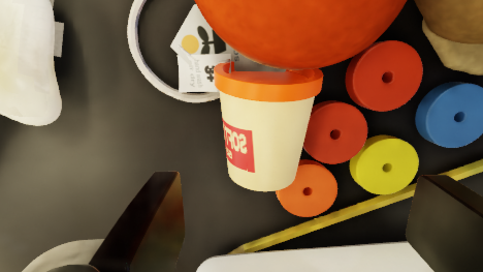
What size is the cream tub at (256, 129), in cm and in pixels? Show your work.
Actual size ≈ 3.7 cm
Opposite edges: (225, 140), (303, 144)
Size in the image = √((303 - 225)² + (144 - 140)²) = 78 px
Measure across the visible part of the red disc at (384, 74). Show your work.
Actual size ≈ 3.5 cm
Opposite edges: (384, 41), (384, 111)
Size in the image = 111 - 41 = 70 px
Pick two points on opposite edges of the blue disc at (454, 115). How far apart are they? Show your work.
Actual size ≈ 3.6 cm
Opposite edges: (454, 81), (454, 147)
Size in the image = 147 - 81 = 66 px
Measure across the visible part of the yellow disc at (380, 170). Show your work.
Actual size ≈ 3.4 cm
Opposite edges: (365, 189), (404, 141)
Size in the image = √((404 - 365)² + (189 - 141)²) = 62 px
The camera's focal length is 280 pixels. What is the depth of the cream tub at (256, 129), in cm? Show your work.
Distance from the camera = focal length · actual size / size in the image = 280 · 3.7 / 78 = 13.3 cm
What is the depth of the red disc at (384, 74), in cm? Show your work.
Distance from the camera = focal length · actual size / size in the image = 280 · 3.5 / 70 = 14.0 cm
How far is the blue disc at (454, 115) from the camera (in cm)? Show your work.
Distance from the camera = focal length · actual size / size in the image = 280 · 3.6 / 66 = 15.3 cm
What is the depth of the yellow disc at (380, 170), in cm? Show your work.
Distance from the camera = focal length · actual size / size in the image = 280 · 3.4 / 62 = 15.4 cm
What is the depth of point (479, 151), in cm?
17.2
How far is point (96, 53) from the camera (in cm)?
15.1
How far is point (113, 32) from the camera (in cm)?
14.7
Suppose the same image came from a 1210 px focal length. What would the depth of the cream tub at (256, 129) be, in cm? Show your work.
Distance from the camera = focal length · actual size / size in the image = 1210 · 3.7 / 78 = 57.4 cm
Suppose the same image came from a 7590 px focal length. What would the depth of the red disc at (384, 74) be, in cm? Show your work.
Distance from the camera = focal length · actual size / size in the image = 7590 · 3.5 / 70 = 379.5 cm
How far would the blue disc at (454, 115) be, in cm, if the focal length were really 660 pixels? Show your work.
Distance from the camera = focal length · actual size / size in the image = 660 · 3.6 / 66 = 36.0 cm
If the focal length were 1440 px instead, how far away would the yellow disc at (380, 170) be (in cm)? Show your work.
Distance from the camera = focal length · actual size / size in the image = 1440 · 3.4 / 62 = 79.0 cm
